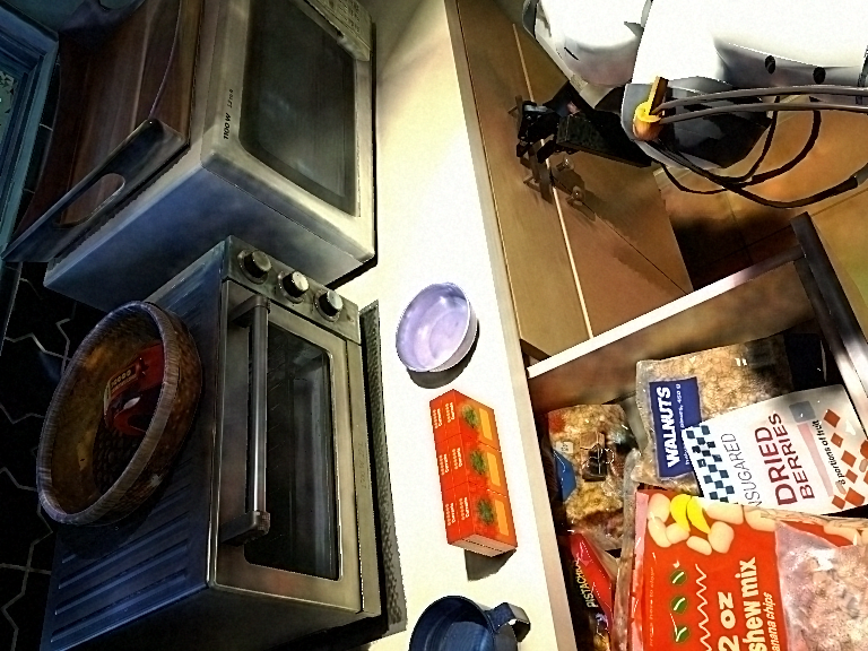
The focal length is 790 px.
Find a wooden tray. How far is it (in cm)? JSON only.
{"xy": [150, 103], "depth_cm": 109.9}
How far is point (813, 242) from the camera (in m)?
0.78
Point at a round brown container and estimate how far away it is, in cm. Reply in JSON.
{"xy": [109, 463], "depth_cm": 90.2}
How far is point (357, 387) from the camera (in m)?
1.00
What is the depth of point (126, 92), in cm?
118.3
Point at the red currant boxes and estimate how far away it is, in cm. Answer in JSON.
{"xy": [462, 457], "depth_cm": 80.6}
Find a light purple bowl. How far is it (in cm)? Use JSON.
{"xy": [450, 332], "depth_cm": 98.5}
